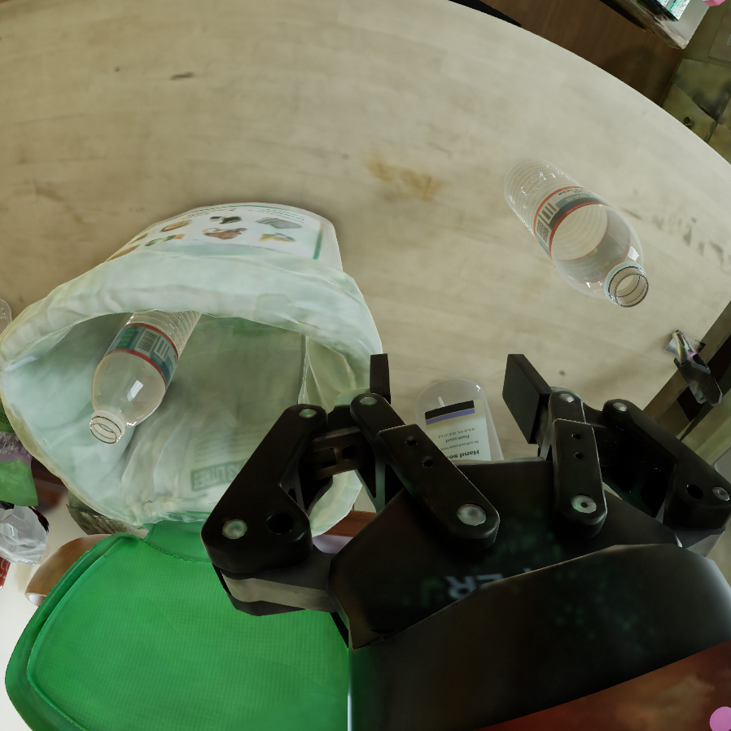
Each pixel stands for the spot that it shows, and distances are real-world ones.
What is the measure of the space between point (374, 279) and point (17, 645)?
1.520ft

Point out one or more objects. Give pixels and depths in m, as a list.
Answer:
- open water bottle [155,356]: 0.303 m

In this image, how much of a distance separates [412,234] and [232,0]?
27.6 cm

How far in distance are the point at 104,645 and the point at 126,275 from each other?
26.2 centimetres

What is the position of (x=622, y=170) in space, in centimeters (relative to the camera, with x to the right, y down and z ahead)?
(24.5, -20.0, 32.2)

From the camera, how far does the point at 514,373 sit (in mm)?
159

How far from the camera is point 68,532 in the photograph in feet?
1.661

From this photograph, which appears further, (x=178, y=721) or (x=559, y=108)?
(x=559, y=108)

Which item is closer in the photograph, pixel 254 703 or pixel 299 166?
pixel 254 703

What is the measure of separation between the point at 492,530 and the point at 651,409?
1079 mm

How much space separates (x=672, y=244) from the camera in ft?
1.203

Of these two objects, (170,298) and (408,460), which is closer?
(408,460)

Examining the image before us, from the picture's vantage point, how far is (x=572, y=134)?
30.7 cm

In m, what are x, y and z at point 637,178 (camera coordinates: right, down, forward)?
(0.266, -0.197, 0.325)

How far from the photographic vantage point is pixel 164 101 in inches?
11.29

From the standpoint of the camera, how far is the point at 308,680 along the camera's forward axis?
0.674 ft

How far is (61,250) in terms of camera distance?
37.0cm

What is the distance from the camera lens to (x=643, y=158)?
12.20 inches
